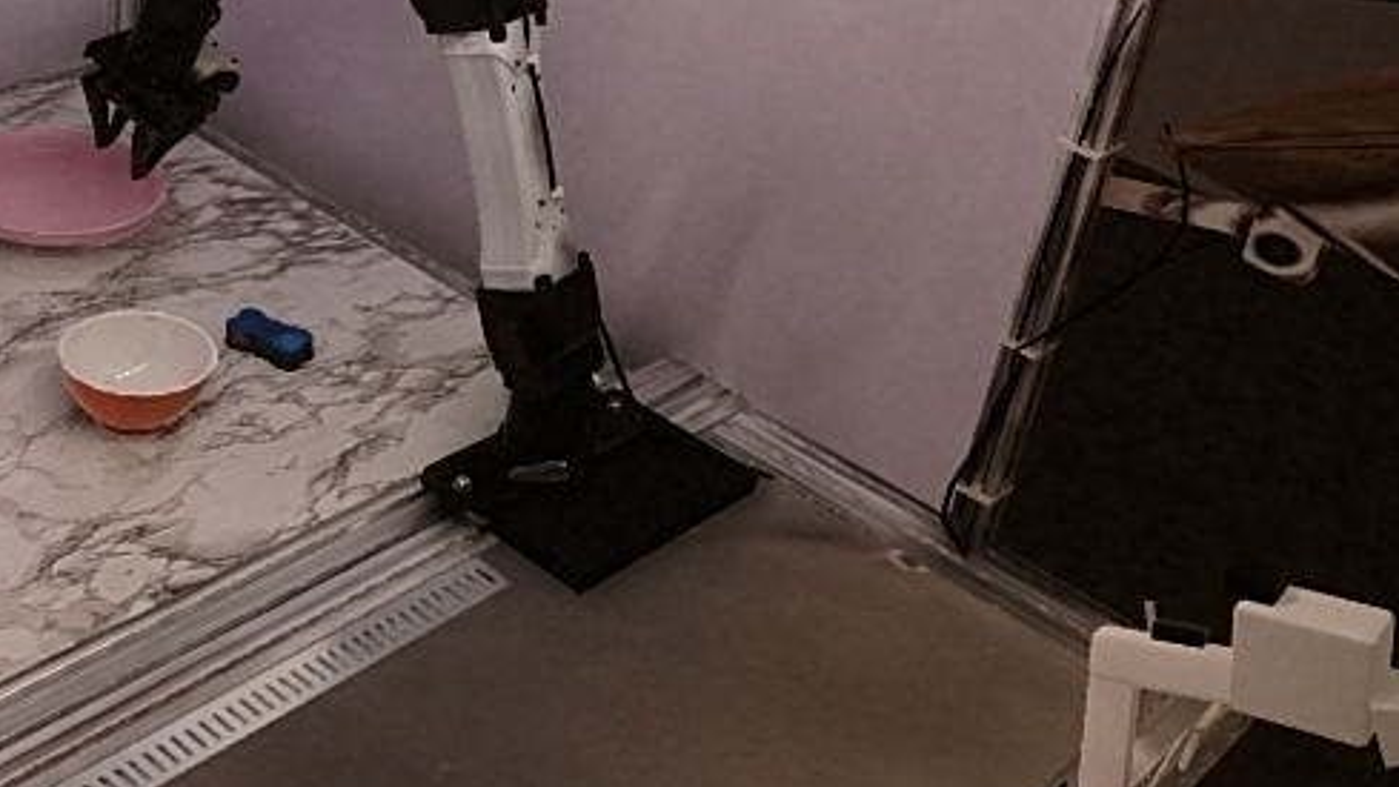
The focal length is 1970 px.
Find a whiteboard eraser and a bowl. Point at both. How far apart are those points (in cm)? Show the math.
Whiteboard eraser: pixel (270, 333), depth ~ 159.5 cm
Bowl: pixel (170, 364), depth ~ 152.6 cm
Offset across the image ~ 7.2 cm
Depth offset = 159.5 - 152.6 = 6.9 cm
Total distance = sqrt(offset across the image**2 + depth offset**2) = sqrt(7.2**2 + 6.9**2) = 10.0 cm
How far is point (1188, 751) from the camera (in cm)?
131.9
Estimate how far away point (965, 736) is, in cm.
131.9
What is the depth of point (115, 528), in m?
1.378
